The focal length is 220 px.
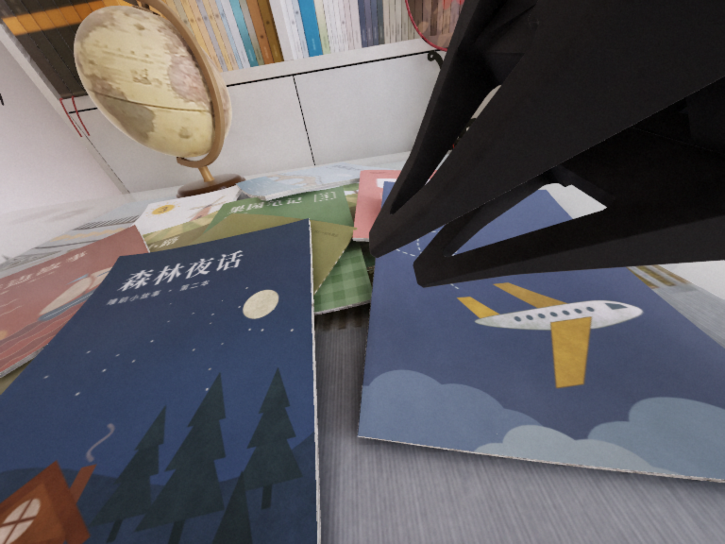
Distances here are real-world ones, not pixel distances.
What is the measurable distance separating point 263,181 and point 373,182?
0.203m

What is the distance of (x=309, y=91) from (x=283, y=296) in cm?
52.0

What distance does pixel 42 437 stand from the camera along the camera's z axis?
102 millimetres

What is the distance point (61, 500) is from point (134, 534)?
38 mm

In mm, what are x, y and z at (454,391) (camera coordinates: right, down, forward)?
(42, 54, 102)

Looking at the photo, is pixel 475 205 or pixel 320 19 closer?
pixel 475 205

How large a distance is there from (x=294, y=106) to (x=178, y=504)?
23.99 inches

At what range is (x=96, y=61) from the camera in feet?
0.973

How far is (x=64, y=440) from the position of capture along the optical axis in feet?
0.328

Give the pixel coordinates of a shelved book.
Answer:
(25, 17)

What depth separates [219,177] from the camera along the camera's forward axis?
488 millimetres

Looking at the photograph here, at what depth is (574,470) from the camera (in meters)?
0.083

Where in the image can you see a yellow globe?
(174, 103)

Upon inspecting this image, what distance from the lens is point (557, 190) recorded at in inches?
10.70

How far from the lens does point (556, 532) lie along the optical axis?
72 mm

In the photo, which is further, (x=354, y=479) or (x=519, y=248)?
(x=354, y=479)

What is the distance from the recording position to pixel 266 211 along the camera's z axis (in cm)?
26.8

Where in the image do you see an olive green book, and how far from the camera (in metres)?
[323,260], 0.172 metres

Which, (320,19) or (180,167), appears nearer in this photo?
(320,19)

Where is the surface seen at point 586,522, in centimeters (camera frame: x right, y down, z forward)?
(7.3, 8.2, 7.3)
